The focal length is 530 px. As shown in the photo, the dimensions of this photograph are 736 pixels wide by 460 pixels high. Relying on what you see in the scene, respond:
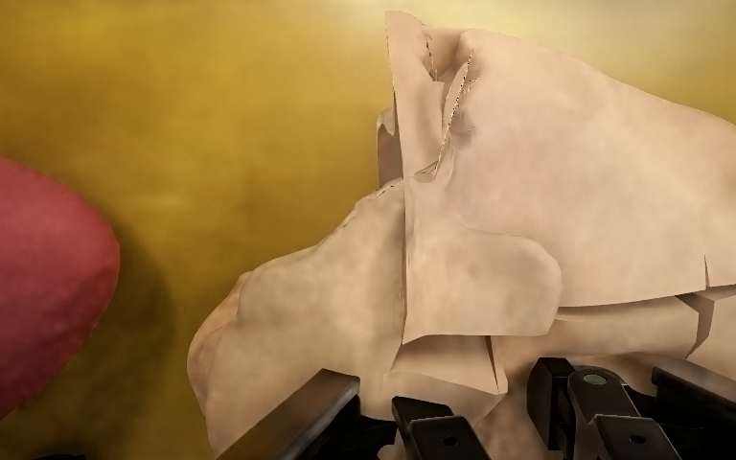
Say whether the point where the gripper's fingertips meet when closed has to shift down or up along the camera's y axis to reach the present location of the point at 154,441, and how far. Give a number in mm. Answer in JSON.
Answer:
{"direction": "down", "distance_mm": 65}

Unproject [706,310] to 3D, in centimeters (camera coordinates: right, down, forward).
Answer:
(8.7, 2.1, 13.7)

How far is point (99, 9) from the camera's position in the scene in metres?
0.22

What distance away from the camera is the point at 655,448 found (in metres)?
0.09

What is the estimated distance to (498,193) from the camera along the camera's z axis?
14.2 cm

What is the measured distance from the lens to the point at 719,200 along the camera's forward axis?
13.8 centimetres

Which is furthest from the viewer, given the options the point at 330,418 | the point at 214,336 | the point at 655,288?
the point at 214,336

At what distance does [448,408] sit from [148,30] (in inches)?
7.86

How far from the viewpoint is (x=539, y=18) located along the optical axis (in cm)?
22.5

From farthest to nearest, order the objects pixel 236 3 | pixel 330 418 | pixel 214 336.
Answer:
pixel 236 3 > pixel 214 336 > pixel 330 418

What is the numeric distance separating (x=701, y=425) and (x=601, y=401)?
0.02m

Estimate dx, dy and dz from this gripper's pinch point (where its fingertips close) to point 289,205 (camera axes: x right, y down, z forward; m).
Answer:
(-0.067, -0.050, 0.067)

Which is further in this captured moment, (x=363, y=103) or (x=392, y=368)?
(x=363, y=103)

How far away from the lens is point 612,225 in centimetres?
13.3

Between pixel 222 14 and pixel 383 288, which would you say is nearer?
pixel 383 288

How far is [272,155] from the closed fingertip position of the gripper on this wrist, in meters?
0.12

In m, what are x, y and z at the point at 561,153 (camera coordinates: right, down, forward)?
(0.050, -0.020, 0.137)

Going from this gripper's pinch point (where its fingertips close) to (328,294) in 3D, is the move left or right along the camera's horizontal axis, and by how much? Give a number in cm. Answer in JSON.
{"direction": "left", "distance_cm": 4.1}

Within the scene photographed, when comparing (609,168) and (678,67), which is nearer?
(609,168)

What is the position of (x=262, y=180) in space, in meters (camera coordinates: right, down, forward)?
(-0.047, -0.022, 0.238)

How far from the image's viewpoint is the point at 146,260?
0.802 ft

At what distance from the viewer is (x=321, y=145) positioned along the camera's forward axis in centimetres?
23.5

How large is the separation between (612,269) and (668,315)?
19 millimetres

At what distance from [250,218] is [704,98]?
8.12 inches

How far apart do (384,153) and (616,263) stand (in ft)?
0.24

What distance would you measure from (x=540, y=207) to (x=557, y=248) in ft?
0.04

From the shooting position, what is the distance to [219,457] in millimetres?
94
